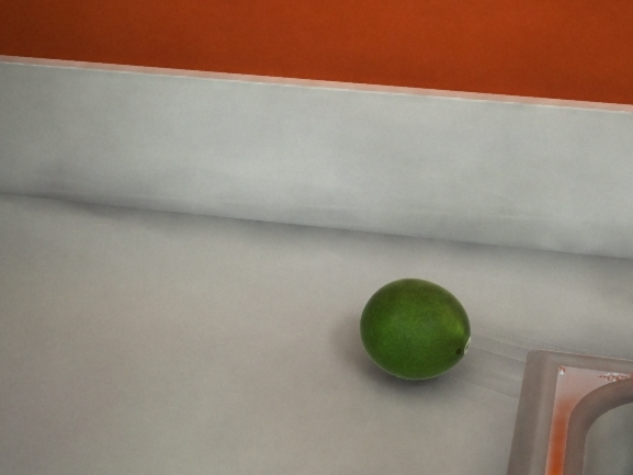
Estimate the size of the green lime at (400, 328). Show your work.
Physical span: about 6.1 cm
Opposite edges: (359, 328), (470, 328)
Apparent span = 470 - 359 = 111 px
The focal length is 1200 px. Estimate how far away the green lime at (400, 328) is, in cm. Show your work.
Distance = focal length * physical span / apparent span = 1200 * 6.1 / 111 = 65.9 cm
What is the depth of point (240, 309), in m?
0.747
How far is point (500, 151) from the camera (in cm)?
78.5
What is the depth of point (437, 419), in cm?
64.9
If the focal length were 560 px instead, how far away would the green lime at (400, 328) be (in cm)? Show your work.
Distance = focal length * physical span / apparent span = 560 * 6.1 / 111 = 30.8 cm
